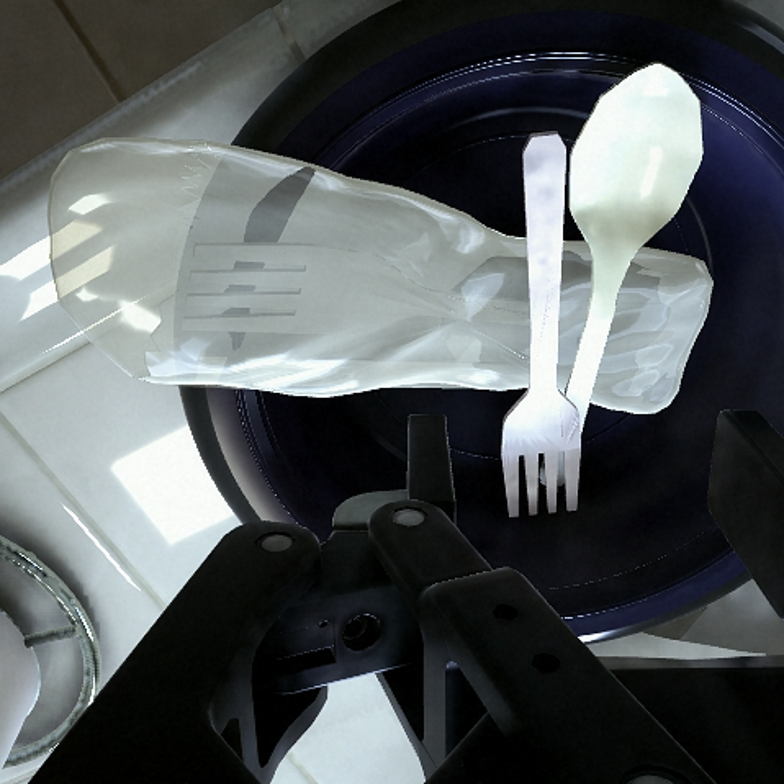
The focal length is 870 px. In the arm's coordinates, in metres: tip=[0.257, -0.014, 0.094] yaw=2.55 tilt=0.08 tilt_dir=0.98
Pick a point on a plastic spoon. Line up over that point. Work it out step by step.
Plastic spoon: at (609, 169)
Going straight down, the gripper lands at: (526, 315)
Offset right in the picture ≈ 0.017 m
Offset up in the picture ≈ 0.041 m
Picture right, in the arm's axes = (cos(yaw), sin(yaw)) = (cos(2.55), sin(2.55)) = (-0.830, 0.558)
Picture up, in the arm's axes = (-sin(yaw), cos(yaw)) = (-0.558, -0.830)
Move = offset right × picture right + offset up × picture up = 0.017 × (-0.830, 0.558) + 0.041 × (-0.558, -0.830) = (-0.037, -0.025) m
Target = tip + move = (0.257, -0.014) + (-0.037, -0.025) = (0.220, -0.039) m
Length of the move = √((-0.037)² + (-0.025)²) = 0.045 m
Already lined up (within 0.02 m)? 0.045 ≥ 0.02, so no
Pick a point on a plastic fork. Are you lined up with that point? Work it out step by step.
Plastic fork: at (542, 411)
Going straight down, the gripper lands at: (526, 315)
Offset right in the picture ≈ 0.007 m
Offset up in the picture ≈ -0.034 m
Picture right, in the arm's axes = (cos(yaw), sin(yaw)) = (cos(2.55), sin(2.55)) = (-0.830, 0.558)
Picture up, in the arm's axes = (-sin(yaw), cos(yaw)) = (-0.558, -0.830)
Move = offset right × picture right + offset up × picture up = 0.007 × (-0.830, 0.558) + (-0.034) × (-0.558, -0.830) = (0.013, 0.032) m
Target = tip + move = (0.257, -0.014) + (0.013, 0.032) = (0.270, 0.018) m
Length of the move = √(0.013² + 0.032²) = 0.035 m
Lined up (within 0.02 m)? 0.035 ≥ 0.02, so no
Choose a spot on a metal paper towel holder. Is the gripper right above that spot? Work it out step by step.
Metal paper towel holder: at (85, 634)
Going straight down, the gripper lands at: (526, 315)
Offset right in the picture ≈ -0.159 m
Offset up in the picture ≈ -0.142 m
Picture right, in the arm's axes = (cos(yaw), sin(yaw)) = (cos(2.55), sin(2.55)) = (-0.830, 0.558)
Picture up, in the arm's axes = (-sin(yaw), cos(yaw)) = (-0.558, -0.830)
Move = offset right × picture right + offset up × picture up = -0.159 × (-0.830, 0.558) + (-0.142) × (-0.558, -0.830) = (0.211, 0.029) m
Target = tip + move = (0.257, -0.014) + (0.211, 0.029) = (0.468, 0.015) m
Length of the move = √(0.211² + 0.029²) = 0.213 m
Lined up (within 0.02 m)? 0.213 ≥ 0.02, so no
